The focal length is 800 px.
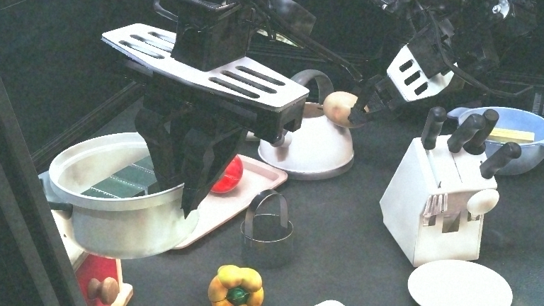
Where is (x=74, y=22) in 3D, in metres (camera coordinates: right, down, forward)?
(-0.268, -0.177, 1.092)

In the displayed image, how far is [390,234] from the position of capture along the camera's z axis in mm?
895

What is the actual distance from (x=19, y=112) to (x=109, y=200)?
49.1 cm

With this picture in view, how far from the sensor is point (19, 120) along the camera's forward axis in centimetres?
100.4

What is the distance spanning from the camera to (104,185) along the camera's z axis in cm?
61.5

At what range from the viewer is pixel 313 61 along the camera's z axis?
1.401m

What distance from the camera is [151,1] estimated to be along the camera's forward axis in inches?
51.24

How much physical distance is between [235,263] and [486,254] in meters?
0.268

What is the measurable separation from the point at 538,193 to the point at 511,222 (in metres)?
0.087

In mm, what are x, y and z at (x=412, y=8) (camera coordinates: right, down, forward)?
(157, -161, 900)

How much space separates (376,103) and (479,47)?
0.180 m

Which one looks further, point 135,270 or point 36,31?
point 36,31

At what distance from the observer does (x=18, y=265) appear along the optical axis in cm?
22.0

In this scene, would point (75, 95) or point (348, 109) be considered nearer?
point (348, 109)

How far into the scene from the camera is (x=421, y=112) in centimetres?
115.3

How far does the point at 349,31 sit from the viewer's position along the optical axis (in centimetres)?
142.9

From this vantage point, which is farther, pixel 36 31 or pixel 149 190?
pixel 36 31
